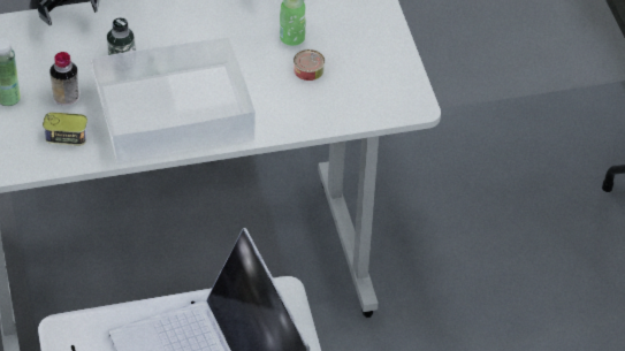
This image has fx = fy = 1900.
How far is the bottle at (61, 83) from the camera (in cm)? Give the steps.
Real size ≈ 6.7 cm
Edges: (50, 85), (79, 82)
Apparent size = √((79 − 50)² + (85 − 82)²) = 29 px
Distance from the camera = focal length × real size / apparent size = 1900 × 6.7 / 29 = 439.0 cm
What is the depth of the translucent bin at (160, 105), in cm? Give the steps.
Real size ≈ 34.2 cm
Edges: (103, 111), (247, 86)
Apparent size = √((247 − 103)² + (111 − 86)²) = 146 px
Distance from the camera = focal length × real size / apparent size = 1900 × 34.2 / 146 = 445.1 cm
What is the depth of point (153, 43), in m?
4.617
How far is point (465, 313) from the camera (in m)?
5.066
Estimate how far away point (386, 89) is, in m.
4.517
